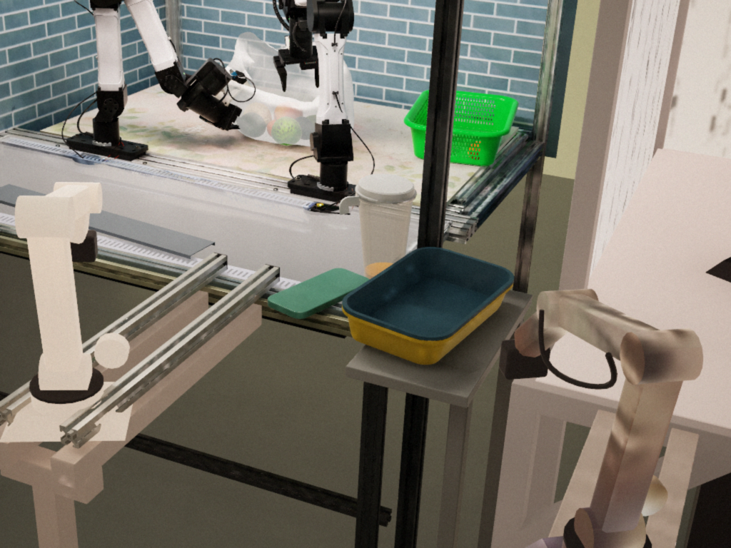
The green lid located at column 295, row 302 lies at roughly 5.8 ft from the camera.
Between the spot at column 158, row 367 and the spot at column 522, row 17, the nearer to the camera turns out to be the spot at column 158, row 367.
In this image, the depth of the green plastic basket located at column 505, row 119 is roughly 9.0 ft.
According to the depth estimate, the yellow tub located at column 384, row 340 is 5.3 ft from the camera.
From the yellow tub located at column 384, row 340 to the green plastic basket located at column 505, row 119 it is 4.2 ft.
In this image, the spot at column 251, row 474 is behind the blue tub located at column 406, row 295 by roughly 1.7 ft.
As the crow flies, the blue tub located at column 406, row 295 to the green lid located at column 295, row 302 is 0.7 ft.
